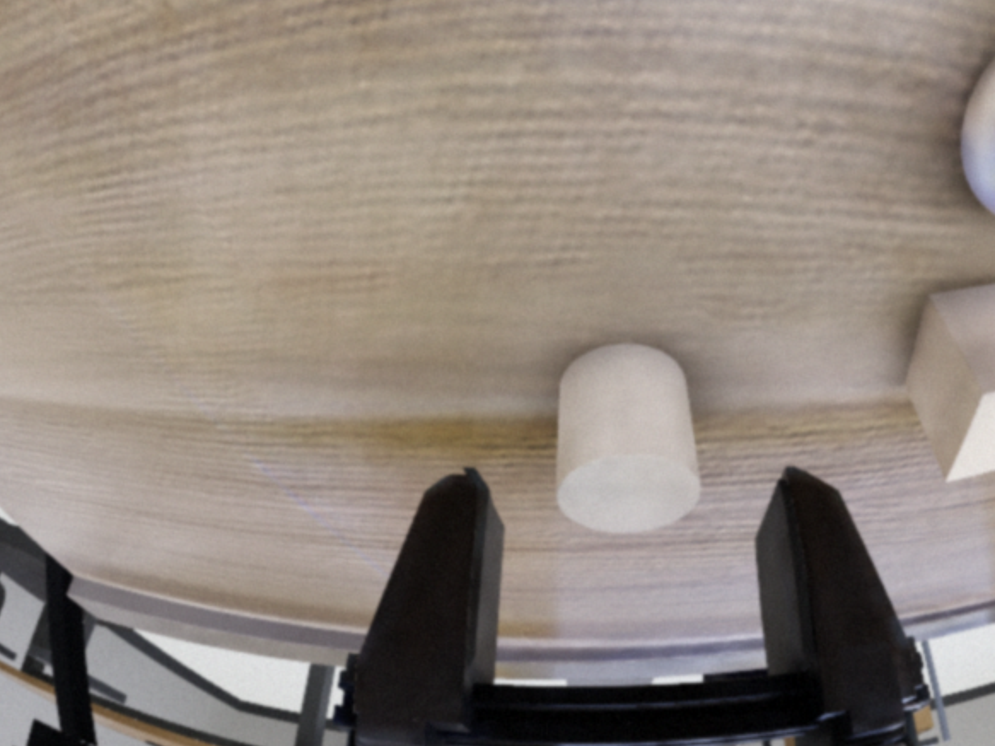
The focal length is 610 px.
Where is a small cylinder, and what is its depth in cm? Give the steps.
Position in the image: (635, 400)
Edges: (628, 343), (628, 532)
Apparent size = 532 − 343 = 189 px
True size ≈ 4.0 cm
Distance from the camera = focal length × true size / apparent size = 610 × 4.0 / 189 = 12.9 cm
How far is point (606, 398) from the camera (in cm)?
11.9
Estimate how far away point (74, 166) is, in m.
0.096
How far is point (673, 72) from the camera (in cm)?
9.0
